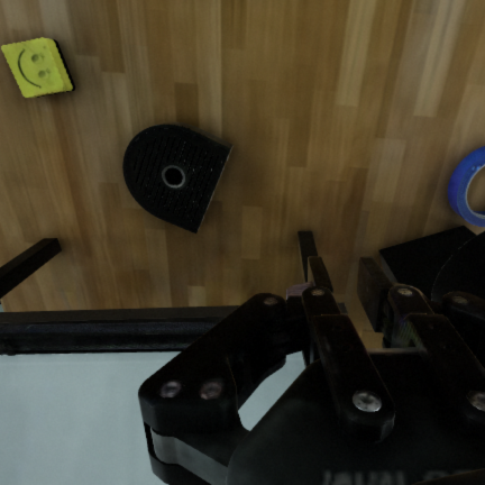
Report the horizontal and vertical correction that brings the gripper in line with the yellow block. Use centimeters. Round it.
left: 30 cm, then up: 13 cm
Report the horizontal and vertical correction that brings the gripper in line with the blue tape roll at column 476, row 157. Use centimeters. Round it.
right: 21 cm, then up: 4 cm
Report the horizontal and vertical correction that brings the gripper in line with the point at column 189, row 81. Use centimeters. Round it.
left: 13 cm, then up: 12 cm
